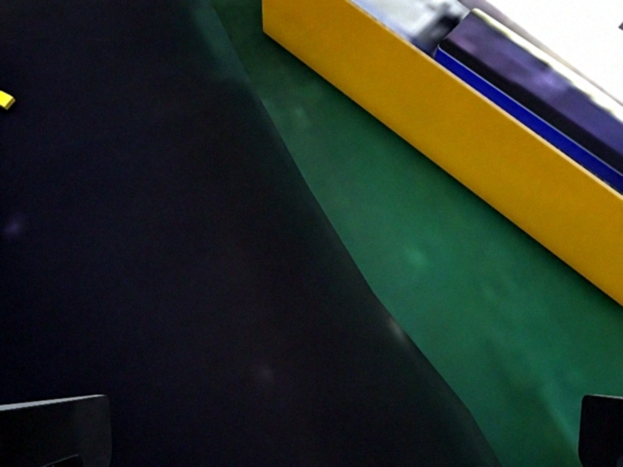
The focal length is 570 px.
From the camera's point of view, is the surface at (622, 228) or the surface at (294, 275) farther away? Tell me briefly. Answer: The surface at (294, 275), it's more distant.
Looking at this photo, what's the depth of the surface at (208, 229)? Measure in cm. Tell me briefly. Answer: 20.9 cm.
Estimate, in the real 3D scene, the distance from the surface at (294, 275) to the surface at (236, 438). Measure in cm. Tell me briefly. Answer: My estimate is 5.8 cm.
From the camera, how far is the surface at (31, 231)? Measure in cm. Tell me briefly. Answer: The depth is 20.5 cm.
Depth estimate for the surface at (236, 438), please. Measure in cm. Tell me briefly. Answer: Estimated at 18.5 cm.
